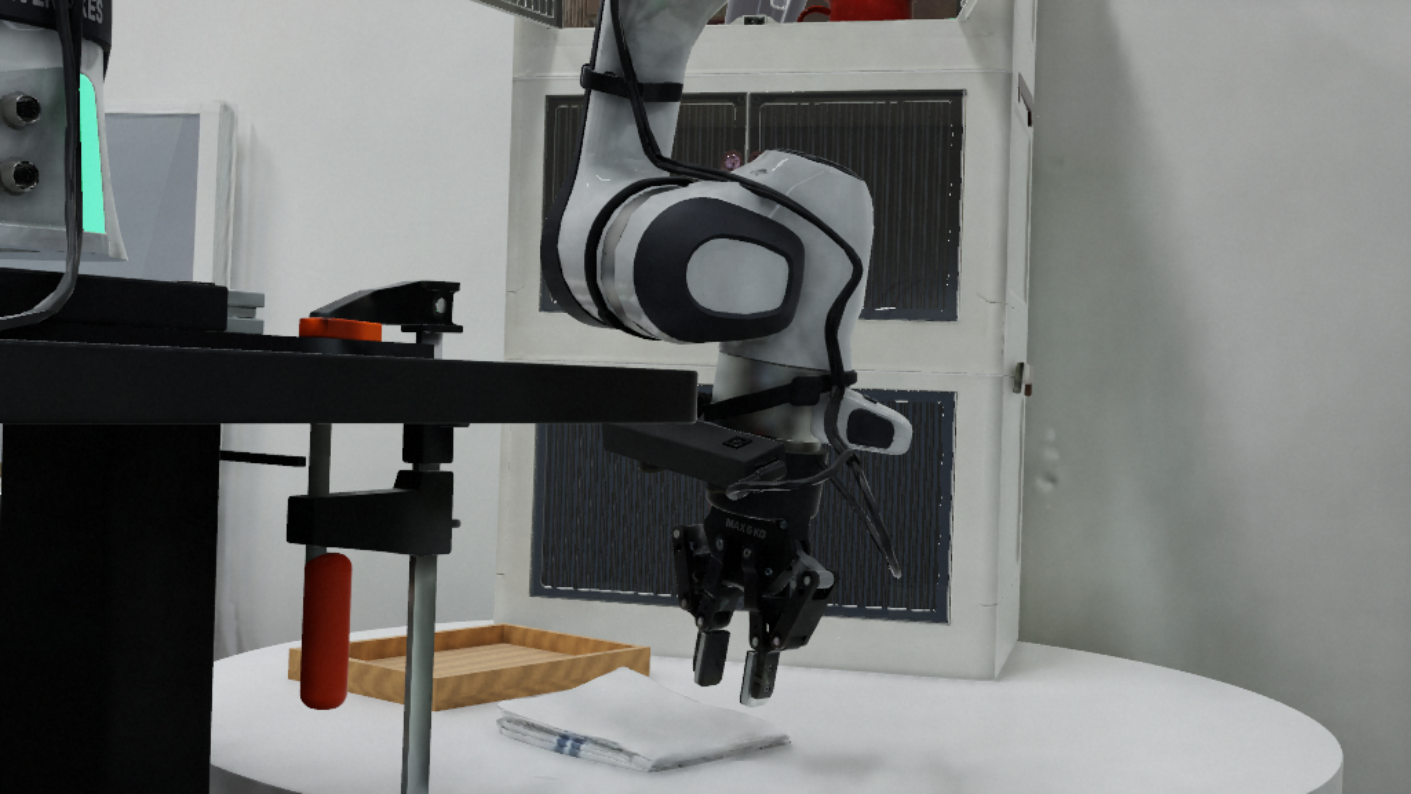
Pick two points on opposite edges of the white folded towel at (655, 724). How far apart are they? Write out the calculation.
Physical span ≈ 17.1 cm
Endpoints: (534, 697), (764, 748)
Span in pixels = √((764 - 534)² + (748 - 697)²) = 236 px
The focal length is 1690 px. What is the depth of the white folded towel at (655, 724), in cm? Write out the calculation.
Distance = focal length · physical span / span in pixels = 1690 · 17.1 / 236 = 122.5 cm
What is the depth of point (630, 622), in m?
1.552
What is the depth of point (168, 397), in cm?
54.6
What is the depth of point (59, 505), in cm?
84.3
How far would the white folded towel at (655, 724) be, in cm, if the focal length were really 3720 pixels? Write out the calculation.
Distance = focal length · physical span / span in pixels = 3720 · 17.1 / 236 = 269.5 cm
